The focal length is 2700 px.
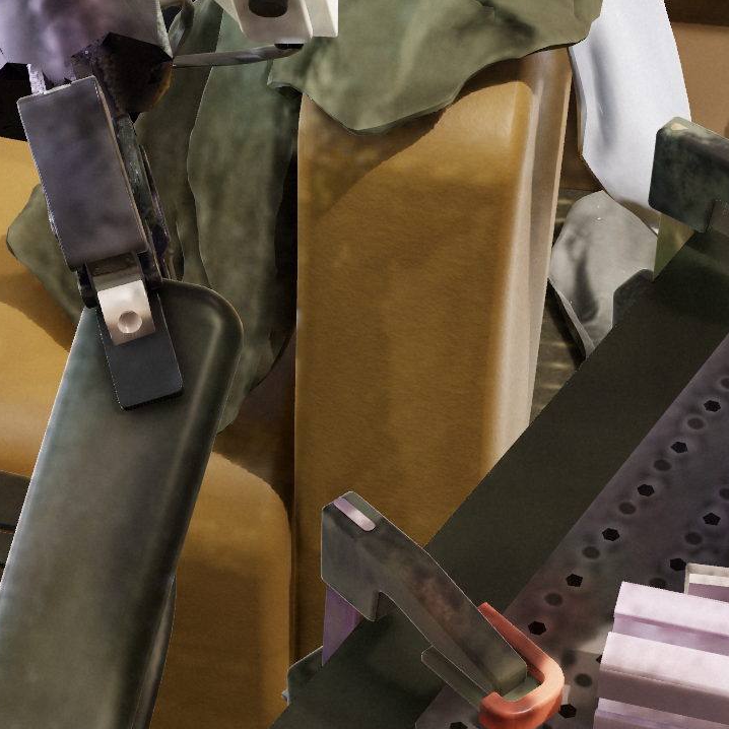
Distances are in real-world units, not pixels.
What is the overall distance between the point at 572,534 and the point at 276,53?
25.8cm

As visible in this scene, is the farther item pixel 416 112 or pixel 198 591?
pixel 198 591

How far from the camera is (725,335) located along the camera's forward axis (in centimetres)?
101.7

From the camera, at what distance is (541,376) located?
6.876 feet

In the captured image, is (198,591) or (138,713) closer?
(138,713)

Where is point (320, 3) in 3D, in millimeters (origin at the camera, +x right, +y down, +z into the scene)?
(-16, -135, 1006)

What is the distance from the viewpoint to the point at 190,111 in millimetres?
1316

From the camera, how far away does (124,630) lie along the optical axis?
0.87 metres

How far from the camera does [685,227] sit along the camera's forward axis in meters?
1.06

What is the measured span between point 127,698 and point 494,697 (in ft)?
0.39

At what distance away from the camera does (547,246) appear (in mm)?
1570

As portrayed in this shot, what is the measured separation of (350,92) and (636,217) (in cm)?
101.7

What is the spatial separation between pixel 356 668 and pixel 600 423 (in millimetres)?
149

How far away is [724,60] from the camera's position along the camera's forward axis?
7.078 ft

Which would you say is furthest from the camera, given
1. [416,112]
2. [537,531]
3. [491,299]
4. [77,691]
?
[491,299]

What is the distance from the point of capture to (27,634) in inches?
34.31

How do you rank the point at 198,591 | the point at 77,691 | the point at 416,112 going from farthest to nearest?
the point at 198,591 → the point at 416,112 → the point at 77,691

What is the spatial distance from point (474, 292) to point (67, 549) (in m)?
0.43

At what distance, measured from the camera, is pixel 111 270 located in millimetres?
891

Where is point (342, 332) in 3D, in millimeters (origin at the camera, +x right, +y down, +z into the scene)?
(-11, -15, 1300)

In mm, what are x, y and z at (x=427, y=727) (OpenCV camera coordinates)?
(20, 115, 854)

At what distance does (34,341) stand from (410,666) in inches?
23.52

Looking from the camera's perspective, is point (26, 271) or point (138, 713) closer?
point (138, 713)
